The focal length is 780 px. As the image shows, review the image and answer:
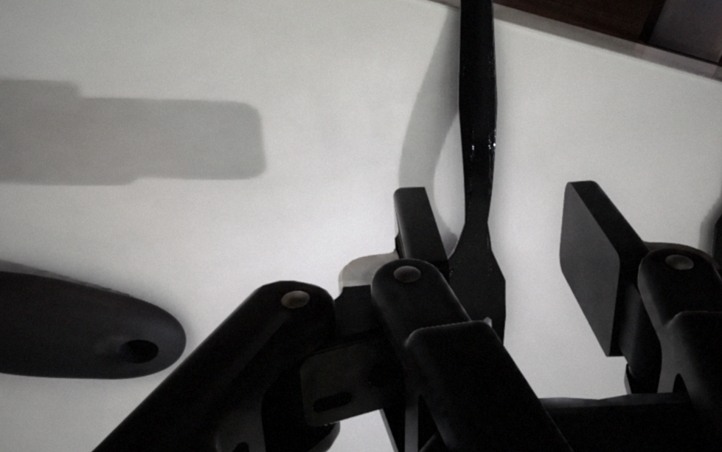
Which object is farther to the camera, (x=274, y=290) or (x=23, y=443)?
(x=23, y=443)

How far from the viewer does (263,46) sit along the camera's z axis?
0.660 ft

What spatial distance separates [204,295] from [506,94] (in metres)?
0.105

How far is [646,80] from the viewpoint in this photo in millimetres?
210

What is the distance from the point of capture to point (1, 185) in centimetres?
21.4

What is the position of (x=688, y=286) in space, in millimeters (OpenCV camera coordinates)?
(51, 9, 121)

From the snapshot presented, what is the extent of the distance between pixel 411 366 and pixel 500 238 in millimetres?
128

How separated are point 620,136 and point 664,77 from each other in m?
0.019

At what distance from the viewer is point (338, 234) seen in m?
0.225

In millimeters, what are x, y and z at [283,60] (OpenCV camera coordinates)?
(-20, -43, 203)

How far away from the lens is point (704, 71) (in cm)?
22.2

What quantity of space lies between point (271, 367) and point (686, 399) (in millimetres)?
56

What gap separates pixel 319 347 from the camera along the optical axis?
0.120m

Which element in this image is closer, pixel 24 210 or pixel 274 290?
pixel 274 290

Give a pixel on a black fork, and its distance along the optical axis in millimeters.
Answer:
[477,103], 203 millimeters

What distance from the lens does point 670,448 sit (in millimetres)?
92

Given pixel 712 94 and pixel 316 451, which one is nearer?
pixel 316 451

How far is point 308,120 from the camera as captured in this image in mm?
210
